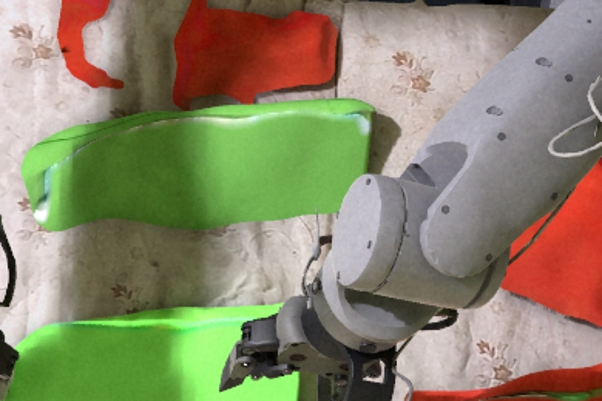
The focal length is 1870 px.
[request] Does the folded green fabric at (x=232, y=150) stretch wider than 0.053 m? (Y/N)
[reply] Y
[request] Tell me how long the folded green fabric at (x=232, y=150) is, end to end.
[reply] Somewhere around 0.29 m.
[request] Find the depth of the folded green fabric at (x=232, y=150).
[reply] It's 1.54 m away.
